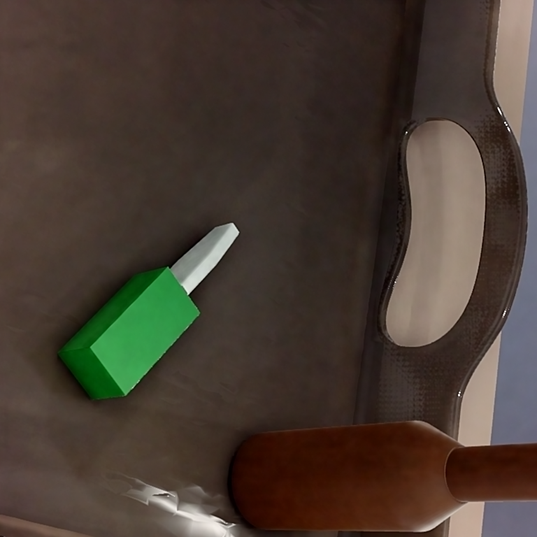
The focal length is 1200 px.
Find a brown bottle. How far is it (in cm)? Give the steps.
Pixel: (286, 474)
Opposite edges: (384, 423), (384, 531)
Apparent span = 531 - 423 = 108 px
Physical span ≈ 2.7 cm
Depth = focal length × physical span / apparent span = 1200 × 2.7 / 108 = 30.0 cm
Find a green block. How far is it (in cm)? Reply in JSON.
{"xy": [130, 322], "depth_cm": 30.6}
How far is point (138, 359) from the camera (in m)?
0.306
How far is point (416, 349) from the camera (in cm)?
38.7
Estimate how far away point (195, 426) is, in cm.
33.6
